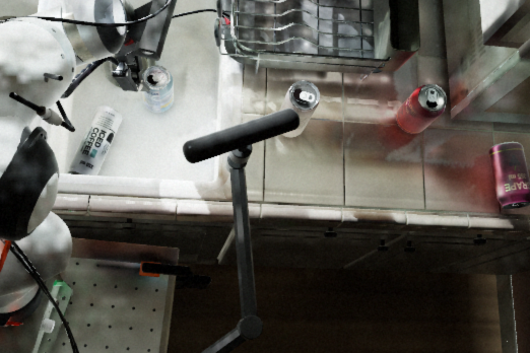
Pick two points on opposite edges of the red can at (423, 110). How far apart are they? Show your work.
True size ≈ 6.4 cm
Opposite edges: (409, 96), (433, 120)
Apparent size = sqrt((433 - 409)^2 + (120 - 96)^2) = 34 px
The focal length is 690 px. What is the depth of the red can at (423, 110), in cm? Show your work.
Depth = focal length * true size / apparent size = 690 * 6.4 / 34 = 129.9 cm
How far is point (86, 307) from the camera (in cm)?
134.2
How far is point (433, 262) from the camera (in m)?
1.887
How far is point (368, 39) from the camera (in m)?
1.414
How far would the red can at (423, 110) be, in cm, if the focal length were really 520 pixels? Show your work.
Depth = focal length * true size / apparent size = 520 * 6.4 / 34 = 97.9 cm
